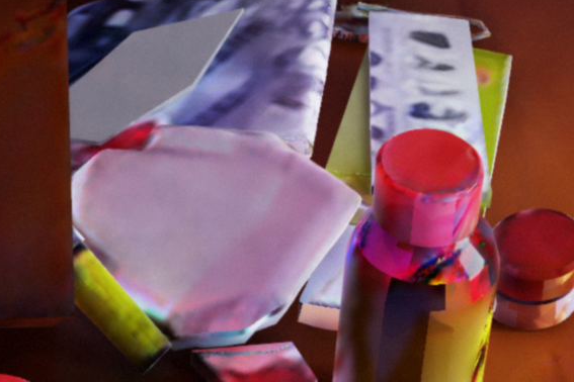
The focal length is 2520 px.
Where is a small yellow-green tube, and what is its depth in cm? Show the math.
Location: (91, 294)
Edges: (94, 323), (128, 294)
Apparent span = √((128 - 94)² + (323 - 294)²) = 45 px
Actual span ≈ 1.3 cm
Depth = focal length × actual span / apparent span = 2520 × 1.3 / 45 = 72.8 cm
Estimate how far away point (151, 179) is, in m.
0.756
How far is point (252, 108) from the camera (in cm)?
78.4
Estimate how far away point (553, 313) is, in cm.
76.5
